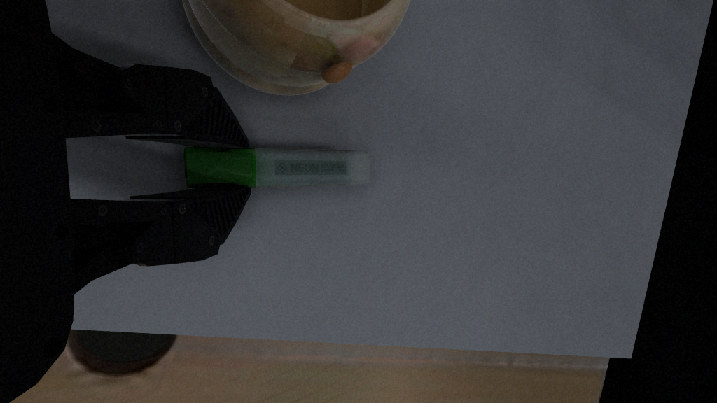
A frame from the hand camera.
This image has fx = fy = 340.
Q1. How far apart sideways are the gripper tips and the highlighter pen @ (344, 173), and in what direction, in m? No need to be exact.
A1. For the highlighter pen @ (344, 173): 0.07 m to the right.

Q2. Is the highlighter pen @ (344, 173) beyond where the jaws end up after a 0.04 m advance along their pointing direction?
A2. nope

